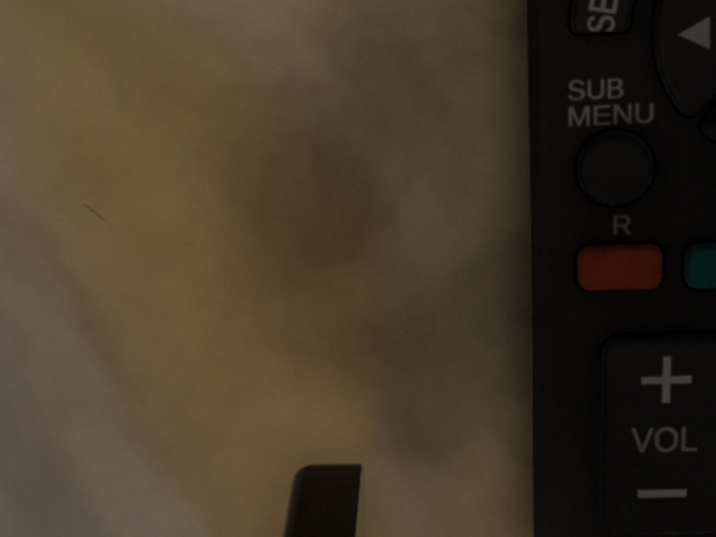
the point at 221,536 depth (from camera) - 19.7 cm
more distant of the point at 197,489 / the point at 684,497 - The point at 197,489
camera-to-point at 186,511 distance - 19.6 cm
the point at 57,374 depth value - 19.3 cm
